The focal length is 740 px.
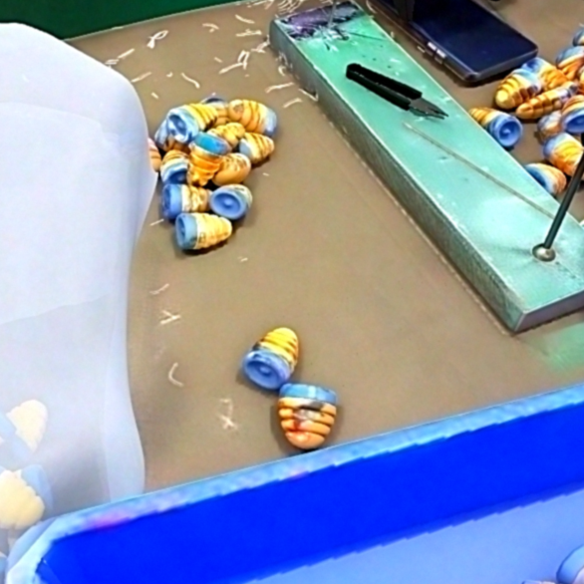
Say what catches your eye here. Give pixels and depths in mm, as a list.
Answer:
- dark blue phone (439,10): 655 mm
- green board (510,258): 456 mm

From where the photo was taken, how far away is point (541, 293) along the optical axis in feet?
1.441

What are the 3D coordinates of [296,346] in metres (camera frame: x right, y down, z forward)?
(0.002, 0.030, 0.410)

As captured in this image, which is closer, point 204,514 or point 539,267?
point 204,514

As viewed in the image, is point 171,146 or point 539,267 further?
point 171,146

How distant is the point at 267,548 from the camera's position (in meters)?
0.325

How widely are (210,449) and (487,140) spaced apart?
11.61 inches

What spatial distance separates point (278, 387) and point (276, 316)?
0.056 metres

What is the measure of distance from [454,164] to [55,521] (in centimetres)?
35.0

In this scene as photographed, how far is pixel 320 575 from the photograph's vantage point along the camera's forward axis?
33.7 centimetres

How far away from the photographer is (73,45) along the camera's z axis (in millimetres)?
610

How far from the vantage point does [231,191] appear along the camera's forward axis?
1.534 feet

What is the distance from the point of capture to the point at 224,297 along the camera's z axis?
0.444 meters

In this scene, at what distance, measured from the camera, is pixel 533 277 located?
44.7 centimetres

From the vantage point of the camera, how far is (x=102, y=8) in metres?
1.971

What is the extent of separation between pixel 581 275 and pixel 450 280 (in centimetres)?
7.3

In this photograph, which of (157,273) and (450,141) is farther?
(450,141)

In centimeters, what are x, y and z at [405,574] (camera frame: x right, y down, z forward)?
(5.1, 12.8, 34.1)
